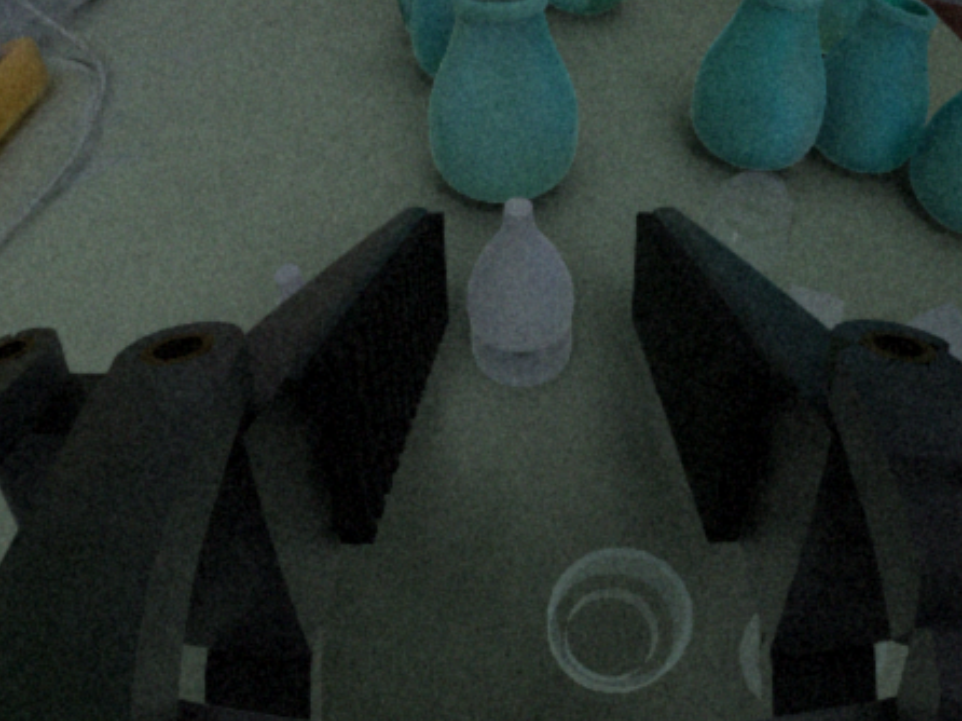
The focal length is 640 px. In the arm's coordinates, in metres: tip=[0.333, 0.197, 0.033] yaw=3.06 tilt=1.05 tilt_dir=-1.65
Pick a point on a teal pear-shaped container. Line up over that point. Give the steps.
Teal pear-shaped container: pixel (768, 85)
Where the gripper would land: (539, 302)
Gap right in the picture ≈ 0.054 m
Gap up in the picture ≈ 0.058 m
Picture right, in the arm's axes = (cos(yaw), sin(yaw)) = (cos(3.06), sin(3.06)) = (-0.997, 0.082)
Picture up, in the arm's axes = (-sin(yaw), cos(yaw)) = (-0.082, -0.997)
Move = gap right * picture right + gap up * picture up = 0.054 * (-0.997, 0.082) + 0.058 * (-0.082, -0.997) = (-0.059, -0.053) m
Target = tip + move = (0.333, 0.197) + (-0.059, -0.053) = (0.274, 0.144) m
Length of the move = sqrt((-0.059)^2 + (-0.053)^2) = 0.079 m
Lined up to begin with (within 0.02 m)? 0.079 >= 0.02, so no
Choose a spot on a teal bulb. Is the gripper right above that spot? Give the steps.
Teal bulb: pixel (518, 96)
Where the gripper would land: (539, 302)
Gap right in the picture ≈ -0.005 m
Gap up in the picture ≈ 0.042 m
Picture right, in the arm's axes = (cos(yaw), sin(yaw)) = (cos(3.06), sin(3.06)) = (-0.997, 0.082)
Picture up, in the arm's axes = (-sin(yaw), cos(yaw)) = (-0.082, -0.997)
Move = gap right * picture right + gap up * picture up = -0.005 * (-0.997, 0.082) + 0.042 * (-0.082, -0.997) = (0.002, -0.042) m
Target = tip + move = (0.333, 0.197) + (0.002, -0.042) = (0.335, 0.155) m
Length of the move = sqrt(0.002^2 + (-0.042)^2) = 0.042 m
Lined up (within 0.02 m)? 0.042 >= 0.02, so no
